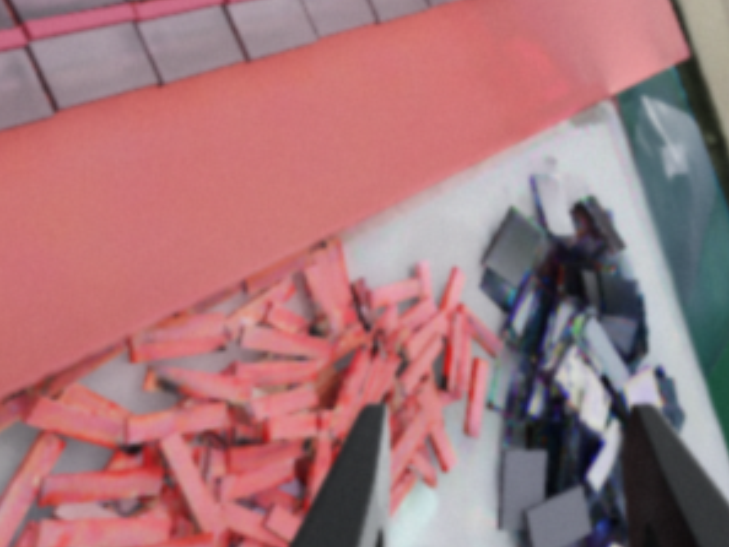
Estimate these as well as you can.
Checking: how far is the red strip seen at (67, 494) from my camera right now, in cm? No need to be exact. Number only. 23
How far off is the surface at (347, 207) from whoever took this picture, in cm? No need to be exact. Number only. 28
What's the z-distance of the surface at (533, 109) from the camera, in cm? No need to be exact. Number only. 35
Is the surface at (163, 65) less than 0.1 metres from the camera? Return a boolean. false
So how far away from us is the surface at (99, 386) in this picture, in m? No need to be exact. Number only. 0.24
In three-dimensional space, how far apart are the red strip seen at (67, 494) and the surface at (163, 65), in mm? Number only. 111
